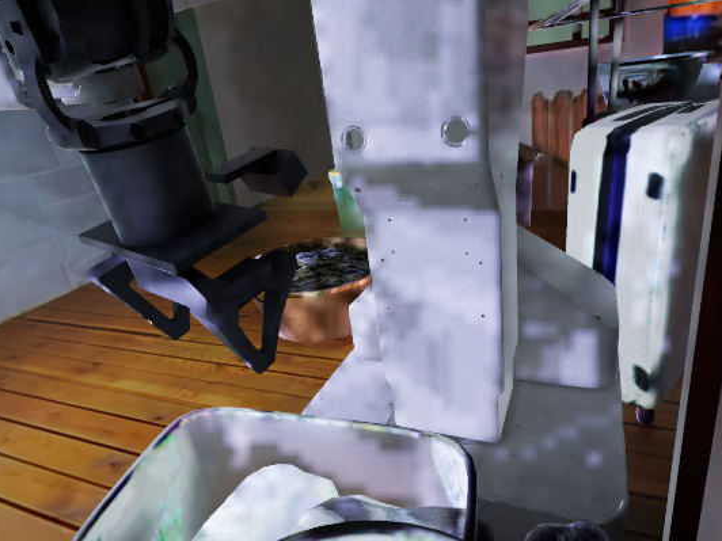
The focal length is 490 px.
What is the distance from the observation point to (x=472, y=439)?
2.428ft

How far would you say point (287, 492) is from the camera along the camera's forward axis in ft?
1.555

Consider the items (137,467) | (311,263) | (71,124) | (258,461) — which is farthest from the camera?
(311,263)

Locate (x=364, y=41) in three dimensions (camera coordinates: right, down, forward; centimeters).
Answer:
(0.4, -24.4, 52.3)

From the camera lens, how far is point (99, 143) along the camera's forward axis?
240mm

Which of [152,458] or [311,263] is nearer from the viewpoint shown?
[152,458]

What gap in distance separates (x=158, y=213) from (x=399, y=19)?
358mm

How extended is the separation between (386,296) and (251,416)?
27.3cm

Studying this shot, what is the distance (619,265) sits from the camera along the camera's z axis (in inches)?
36.98

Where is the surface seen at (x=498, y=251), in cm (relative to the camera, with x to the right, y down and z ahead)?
(17.3, -2.4, 61.7)

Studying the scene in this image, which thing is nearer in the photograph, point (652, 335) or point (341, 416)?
point (341, 416)

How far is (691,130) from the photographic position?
82.0 centimetres

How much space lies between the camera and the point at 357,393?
2.895ft

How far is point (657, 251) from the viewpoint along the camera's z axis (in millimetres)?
880

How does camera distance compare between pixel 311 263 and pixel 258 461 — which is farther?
pixel 311 263

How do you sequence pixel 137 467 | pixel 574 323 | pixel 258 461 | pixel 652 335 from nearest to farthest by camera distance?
1. pixel 137 467
2. pixel 258 461
3. pixel 574 323
4. pixel 652 335

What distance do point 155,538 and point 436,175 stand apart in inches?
18.35

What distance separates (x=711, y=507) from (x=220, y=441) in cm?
43.7

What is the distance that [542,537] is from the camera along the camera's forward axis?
0.334 meters

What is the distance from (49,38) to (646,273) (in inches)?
37.88

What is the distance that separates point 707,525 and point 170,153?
0.440 m

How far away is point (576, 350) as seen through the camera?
79.8cm

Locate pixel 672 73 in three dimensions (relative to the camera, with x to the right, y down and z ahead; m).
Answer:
(0.858, -0.542, 1.349)
